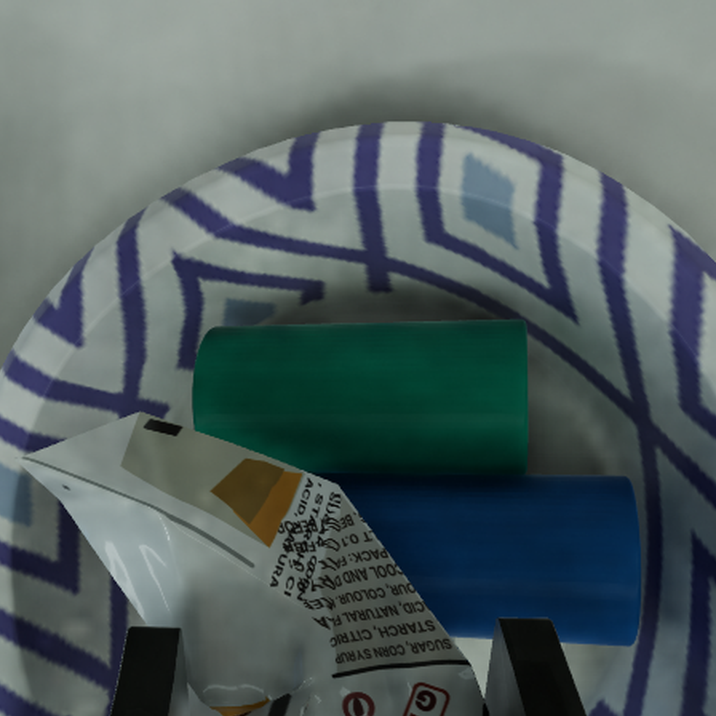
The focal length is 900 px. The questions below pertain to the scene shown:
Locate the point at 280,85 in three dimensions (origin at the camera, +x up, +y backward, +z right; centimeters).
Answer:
(5.8, -19.5, -1.7)

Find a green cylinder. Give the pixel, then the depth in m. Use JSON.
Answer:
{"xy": [366, 387], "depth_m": 0.157}

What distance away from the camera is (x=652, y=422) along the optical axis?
0.163 m

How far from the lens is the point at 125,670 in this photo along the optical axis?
0.370 ft

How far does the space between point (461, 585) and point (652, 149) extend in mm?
94

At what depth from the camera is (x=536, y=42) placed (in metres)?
0.187

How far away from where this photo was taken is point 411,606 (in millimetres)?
127

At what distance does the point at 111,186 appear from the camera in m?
0.200

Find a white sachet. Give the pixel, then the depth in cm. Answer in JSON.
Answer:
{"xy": [330, 672], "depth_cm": 12.8}

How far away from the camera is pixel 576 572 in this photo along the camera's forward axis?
5.85 inches

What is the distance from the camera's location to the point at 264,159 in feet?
0.516

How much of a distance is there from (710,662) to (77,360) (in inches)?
4.76

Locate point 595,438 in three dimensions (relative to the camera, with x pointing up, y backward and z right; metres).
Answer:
(-0.016, -0.179, 0.046)

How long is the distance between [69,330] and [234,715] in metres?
0.073

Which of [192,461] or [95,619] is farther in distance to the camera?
[95,619]

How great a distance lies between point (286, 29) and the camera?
0.195 m

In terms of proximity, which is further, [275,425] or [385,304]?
[385,304]

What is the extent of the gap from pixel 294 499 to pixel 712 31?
12.3cm

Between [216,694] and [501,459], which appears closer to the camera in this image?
[216,694]
